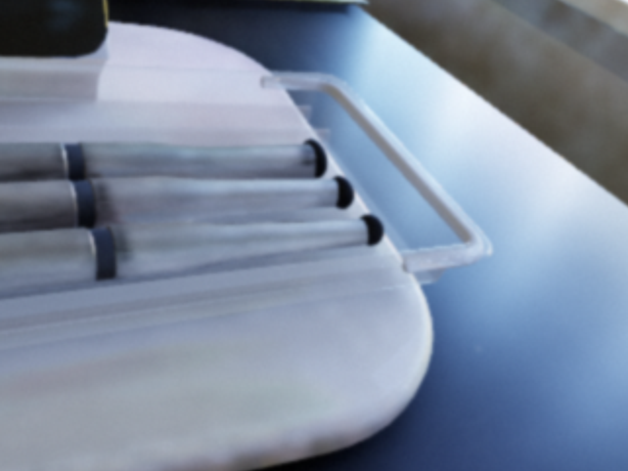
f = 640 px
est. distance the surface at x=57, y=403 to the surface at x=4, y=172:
5 cm
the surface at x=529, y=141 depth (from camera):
28 cm
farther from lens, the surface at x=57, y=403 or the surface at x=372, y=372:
the surface at x=372, y=372
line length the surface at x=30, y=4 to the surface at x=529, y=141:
20 cm
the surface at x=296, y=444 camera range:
11 cm
